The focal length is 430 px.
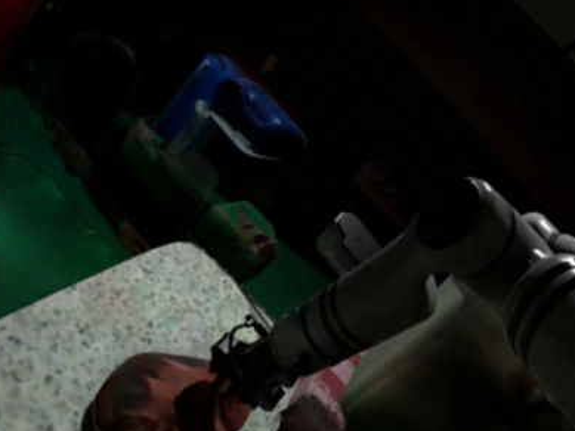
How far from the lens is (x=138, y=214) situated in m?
1.846

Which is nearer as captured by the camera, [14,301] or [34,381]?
[34,381]

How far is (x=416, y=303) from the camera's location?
0.254 m

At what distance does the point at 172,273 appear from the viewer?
24.55 inches

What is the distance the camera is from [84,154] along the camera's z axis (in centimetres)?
202.1

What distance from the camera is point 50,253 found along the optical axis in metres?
1.404

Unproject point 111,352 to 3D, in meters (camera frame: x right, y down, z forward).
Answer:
(-0.194, 0.143, 0.427)

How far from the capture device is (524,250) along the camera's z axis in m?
0.219

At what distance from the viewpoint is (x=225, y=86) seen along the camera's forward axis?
59.34 inches

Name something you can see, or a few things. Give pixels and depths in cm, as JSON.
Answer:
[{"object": "reddish-brown cloth", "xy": [172, 412], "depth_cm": 37.7}]

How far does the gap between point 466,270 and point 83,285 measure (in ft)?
1.391

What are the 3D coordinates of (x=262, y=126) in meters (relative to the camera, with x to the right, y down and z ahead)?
(-0.089, -0.316, 1.505)

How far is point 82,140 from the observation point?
6.729 ft

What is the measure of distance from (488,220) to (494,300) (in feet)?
0.183

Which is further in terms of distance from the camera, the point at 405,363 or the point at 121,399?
the point at 405,363

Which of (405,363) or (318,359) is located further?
(405,363)

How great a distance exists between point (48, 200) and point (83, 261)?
347 millimetres

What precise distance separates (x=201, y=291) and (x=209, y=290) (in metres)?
0.020
